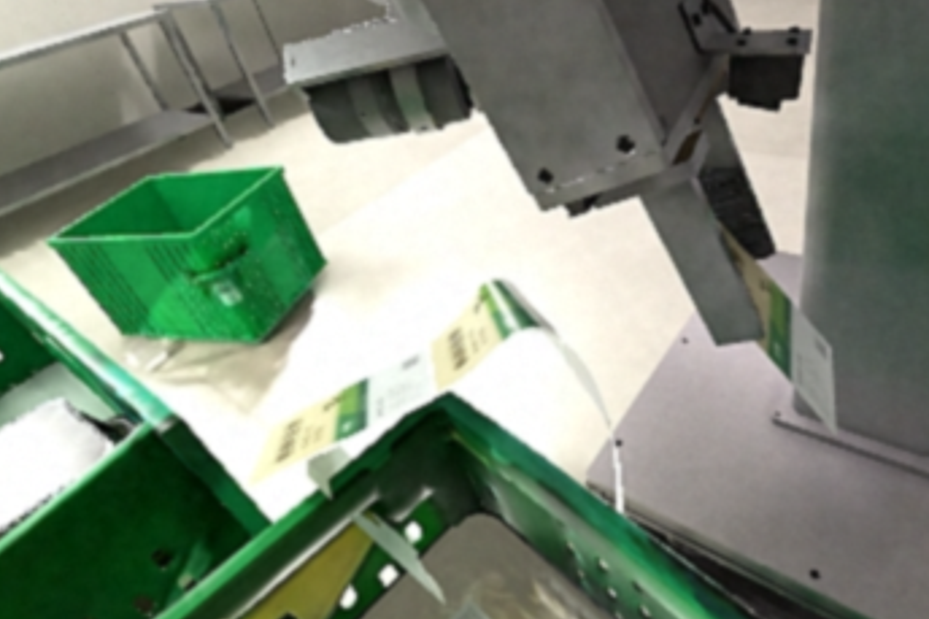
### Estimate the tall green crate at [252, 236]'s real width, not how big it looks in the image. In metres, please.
0.72 m.

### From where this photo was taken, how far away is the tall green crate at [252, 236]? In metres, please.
1.76 m.

